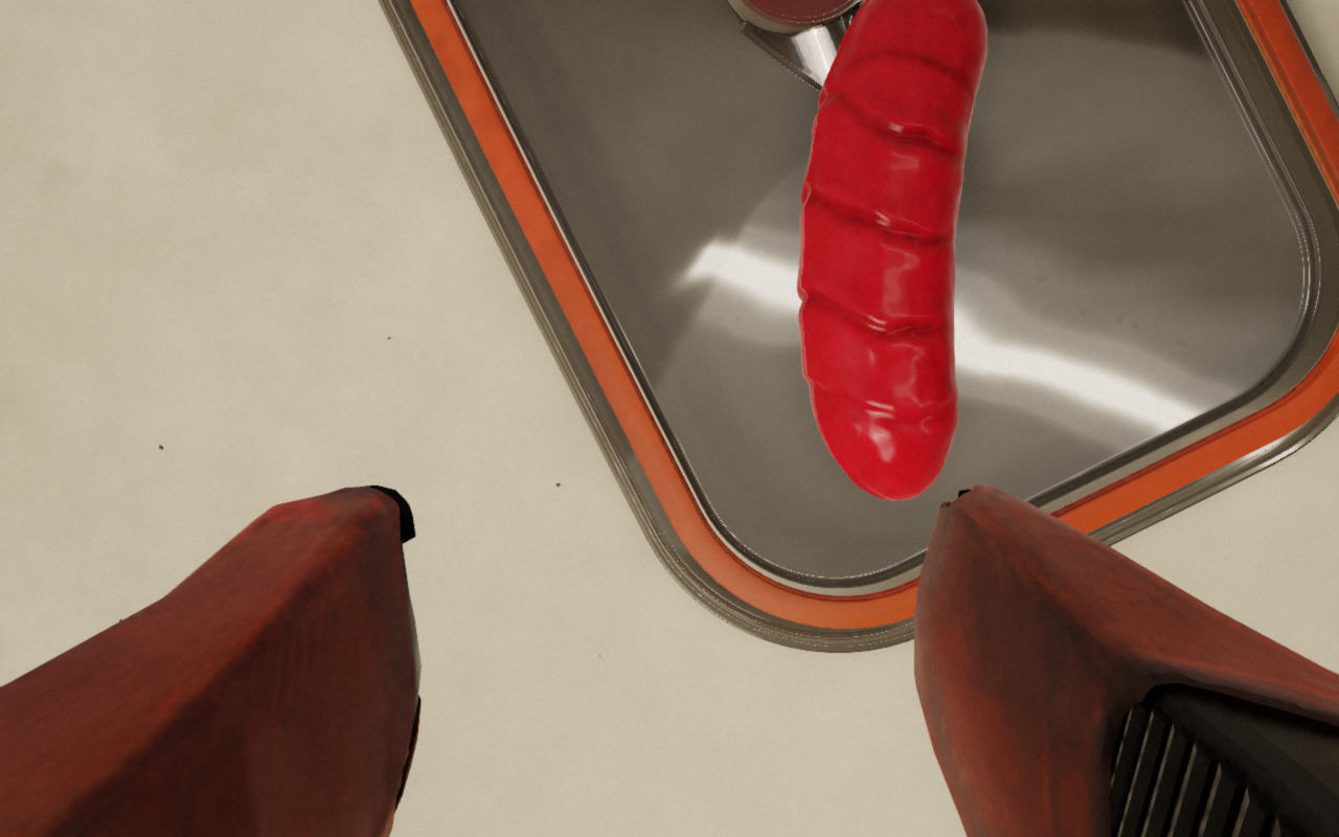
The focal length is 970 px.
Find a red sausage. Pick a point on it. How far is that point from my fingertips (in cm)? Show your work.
Where the fingertips would meet: at (673, 583), depth ≈ 8.8 cm
Red sausage: at (899, 70), depth ≈ 16.6 cm
Ahead = object depth - fingertip depth = 16.6 - 8.8 = 7.8 cm
Right of the fingertips ≈ 3.9 cm
Down from the fingertips ≈ -7.5 cm
Straight-line distance = √(ahead² + right² + down²) = √(7.8² + 3.9² + (-7.5)²) = 11.5 cm
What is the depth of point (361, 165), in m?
0.20
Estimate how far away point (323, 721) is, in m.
0.06
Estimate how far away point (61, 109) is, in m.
0.20
